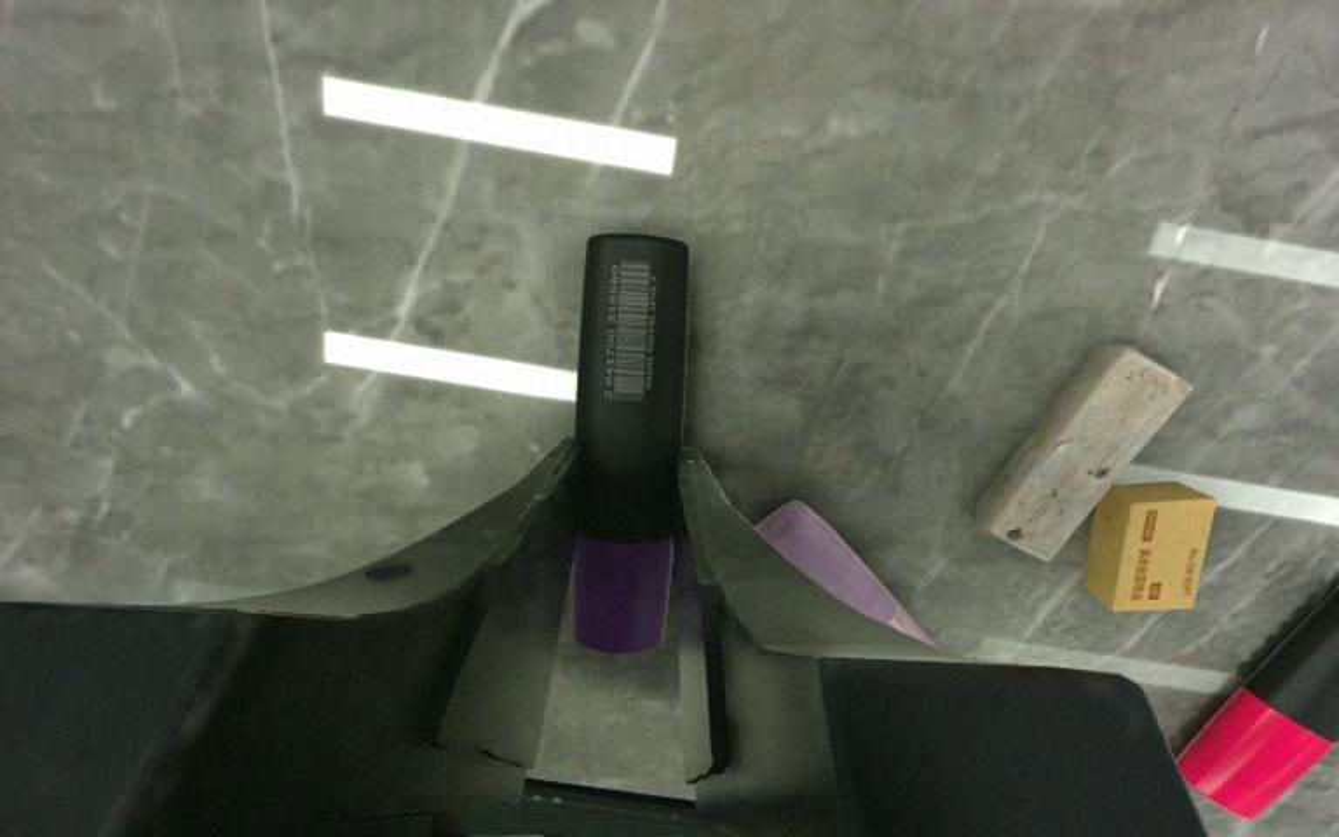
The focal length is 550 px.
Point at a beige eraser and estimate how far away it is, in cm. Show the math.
Location: (1020, 506)
Edges: (1004, 541), (1152, 357)
Apparent span = sqrt((1152 - 1004)**2 + (541 - 357)**2) = 236 px
Physical span ~ 5.5 cm
Distance = focal length * physical span / apparent span = 550 * 5.5 / 236 = 12.8 cm
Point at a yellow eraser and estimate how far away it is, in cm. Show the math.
Location: (1137, 562)
Edges: (1138, 610), (1159, 481)
Apparent span = sqrt((1159 - 1138)**2 + (610 - 481)**2) = 131 px
Physical span ~ 3.5 cm
Distance = focal length * physical span / apparent span = 550 * 3.5 / 131 = 14.7 cm
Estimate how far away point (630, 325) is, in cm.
12.7
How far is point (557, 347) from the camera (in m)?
0.144
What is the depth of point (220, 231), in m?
0.137
